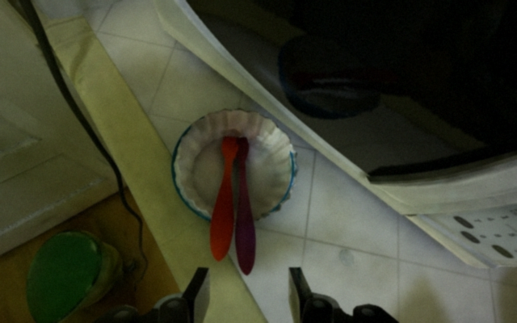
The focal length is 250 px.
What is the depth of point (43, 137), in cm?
65.9
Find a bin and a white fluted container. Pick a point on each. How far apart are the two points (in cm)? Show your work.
Bin: pixel (63, 278), depth ≈ 82.9 cm
White fluted container: pixel (190, 166), depth ≈ 26.4 cm
Difference across the image ≈ 69.4 cm
Depth difference = 82.9 - 26.4 = 56.5 cm
Distance = √(difference across the image² + depth difference²) = √(69.4² + 56.5²) = 89.5 cm
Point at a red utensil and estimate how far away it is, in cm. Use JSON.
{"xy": [220, 245], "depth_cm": 20.8}
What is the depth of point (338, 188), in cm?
30.1
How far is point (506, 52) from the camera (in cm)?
11.2
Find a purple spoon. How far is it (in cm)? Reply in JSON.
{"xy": [248, 239], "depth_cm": 21.3}
